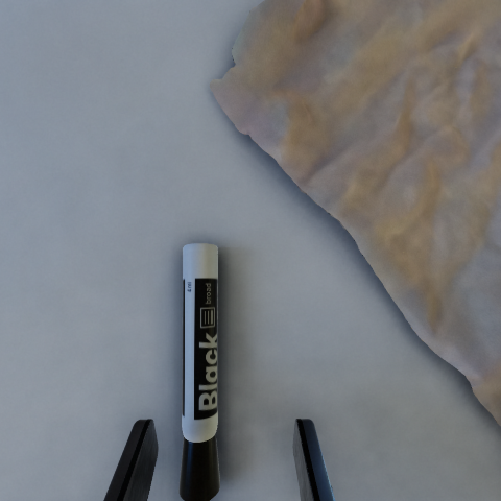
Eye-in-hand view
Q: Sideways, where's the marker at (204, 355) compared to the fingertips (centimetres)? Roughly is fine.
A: Left 1 centimetre
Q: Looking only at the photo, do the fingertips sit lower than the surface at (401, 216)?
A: Yes
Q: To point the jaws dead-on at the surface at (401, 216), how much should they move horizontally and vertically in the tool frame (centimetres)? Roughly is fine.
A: Right 10 centimetres / up 7 centimetres
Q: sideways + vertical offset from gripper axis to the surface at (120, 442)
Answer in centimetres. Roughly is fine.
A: Left 5 centimetres / down 3 centimetres
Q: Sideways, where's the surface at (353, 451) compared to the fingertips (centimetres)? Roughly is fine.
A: Right 6 centimetres
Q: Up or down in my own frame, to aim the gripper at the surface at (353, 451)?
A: Down
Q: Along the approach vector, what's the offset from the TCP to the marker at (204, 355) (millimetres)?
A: About 23 millimetres
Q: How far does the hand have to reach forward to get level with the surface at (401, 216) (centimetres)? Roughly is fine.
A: About 7 centimetres
